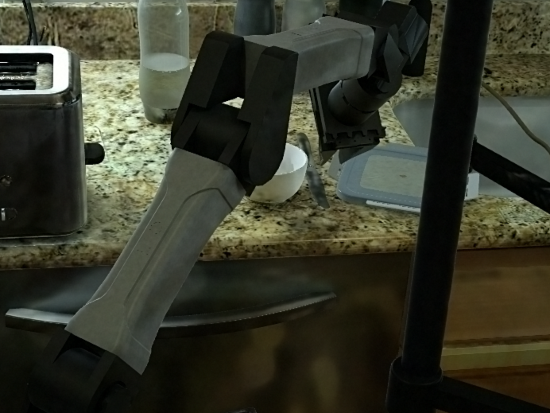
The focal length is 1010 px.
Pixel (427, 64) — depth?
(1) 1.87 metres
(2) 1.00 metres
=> (1)
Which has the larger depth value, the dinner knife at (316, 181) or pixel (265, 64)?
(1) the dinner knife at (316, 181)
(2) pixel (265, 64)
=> (1)
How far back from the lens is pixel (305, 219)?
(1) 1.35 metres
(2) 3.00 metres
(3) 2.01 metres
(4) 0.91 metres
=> (1)
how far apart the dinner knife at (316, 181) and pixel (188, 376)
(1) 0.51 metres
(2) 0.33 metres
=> (2)
